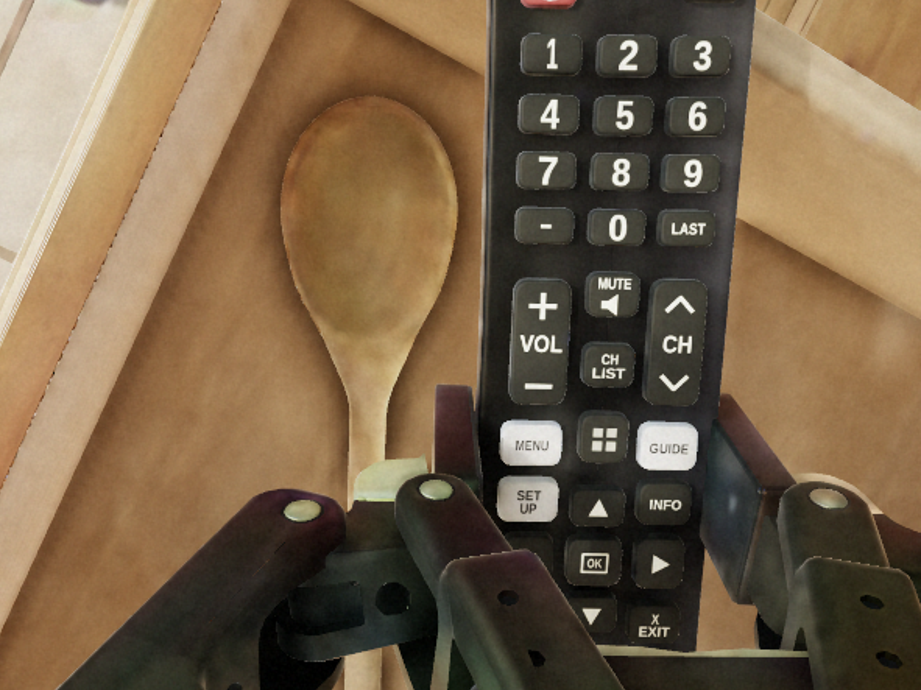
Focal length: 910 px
1. For a straight-on approach to the wooden spoon located at (398, 187), what lateral and vertical repositioning does the gripper need first?
(a) right: 3.7 cm, up: 1.8 cm (b) left: 3.7 cm, up: 1.8 cm
b
2. If the end effector travels 6 cm straight along where it's pointed, does it stop short of the wooden spoon located at (398, 187)?
(a) Yes (b) No
a
